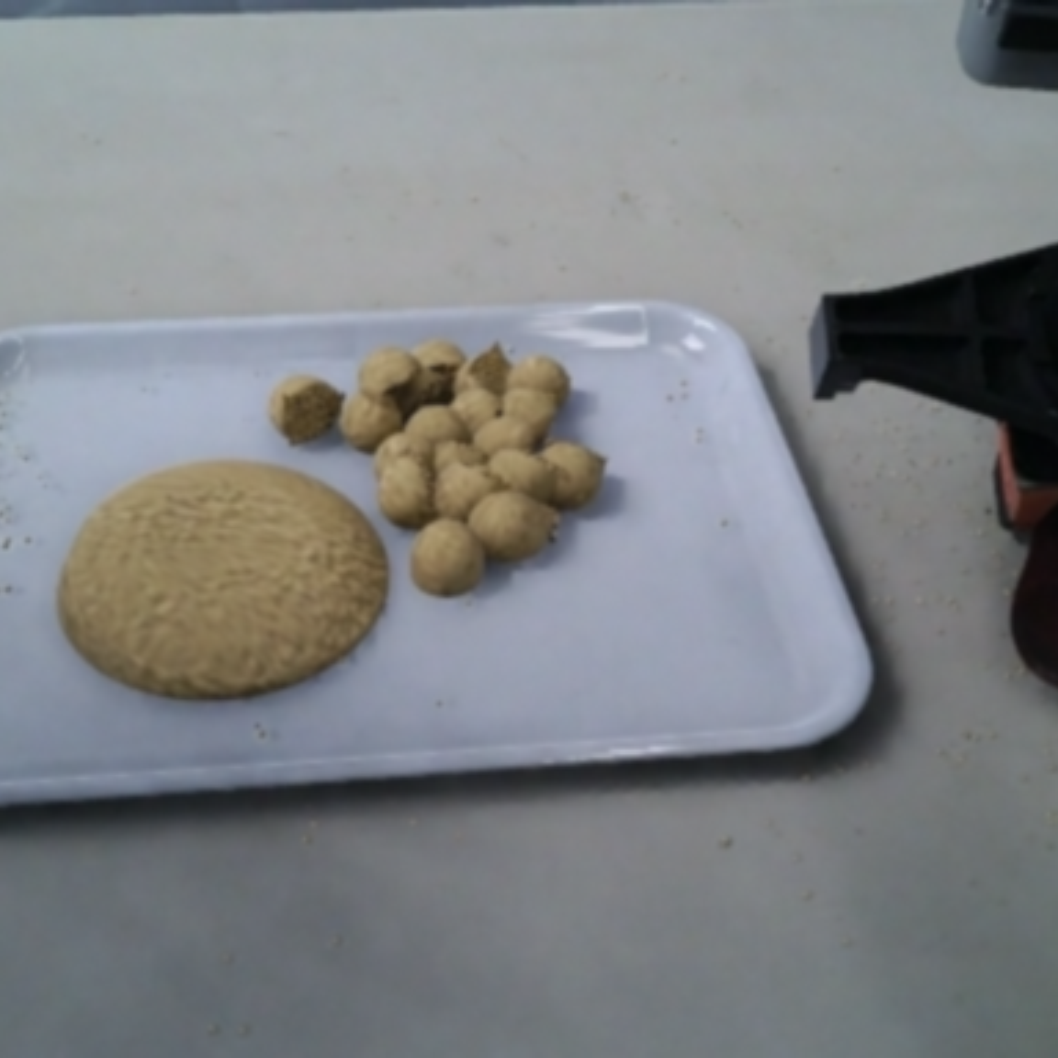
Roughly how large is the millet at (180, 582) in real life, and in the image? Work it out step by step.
Actual size ≈ 9.0 cm
Endpoints: (55, 593), (388, 565)
Apparent size = √((388 - 55)² + (593 - 565)²) = 334 px
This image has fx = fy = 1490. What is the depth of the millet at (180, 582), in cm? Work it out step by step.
Depth = focal length · actual size / apparent size = 1490 · 9.0 / 334 = 40.1 cm
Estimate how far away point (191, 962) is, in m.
0.330
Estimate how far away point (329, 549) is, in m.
0.406
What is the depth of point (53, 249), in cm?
54.1
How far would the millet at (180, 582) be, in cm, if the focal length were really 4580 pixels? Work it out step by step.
Depth = focal length · actual size / apparent size = 4580 · 9.0 / 334 = 123.4 cm
